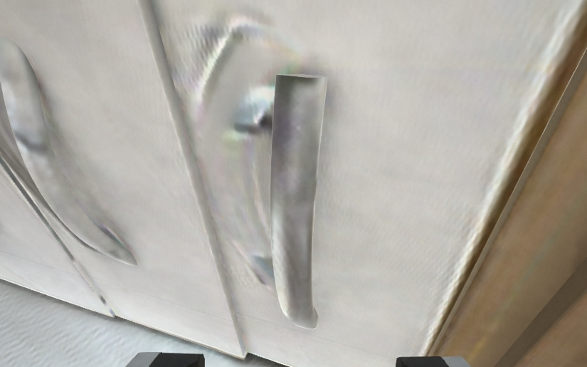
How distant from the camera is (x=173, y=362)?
0.076 metres

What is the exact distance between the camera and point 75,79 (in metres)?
0.152

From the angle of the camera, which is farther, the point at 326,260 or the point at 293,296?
the point at 326,260

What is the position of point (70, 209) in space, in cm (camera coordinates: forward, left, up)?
(19.3, 12.3, -1.4)

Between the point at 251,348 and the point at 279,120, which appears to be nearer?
the point at 279,120

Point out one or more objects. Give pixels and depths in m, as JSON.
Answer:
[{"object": "drawer", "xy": [16, 236], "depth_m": 0.296}]

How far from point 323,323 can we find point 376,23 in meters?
0.198

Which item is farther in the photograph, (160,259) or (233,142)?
(160,259)

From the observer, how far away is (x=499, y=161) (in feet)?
0.392

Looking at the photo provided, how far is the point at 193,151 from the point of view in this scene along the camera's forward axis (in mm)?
168

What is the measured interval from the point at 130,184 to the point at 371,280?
0.144 metres

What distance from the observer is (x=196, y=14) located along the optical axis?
0.120m

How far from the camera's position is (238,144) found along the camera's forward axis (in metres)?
0.155

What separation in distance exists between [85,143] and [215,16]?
0.109 meters

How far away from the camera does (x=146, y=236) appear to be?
0.225m

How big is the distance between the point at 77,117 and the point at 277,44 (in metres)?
0.114

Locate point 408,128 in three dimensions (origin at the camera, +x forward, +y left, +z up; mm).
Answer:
(122, -42, 20)

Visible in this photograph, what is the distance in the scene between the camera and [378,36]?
0.105 meters
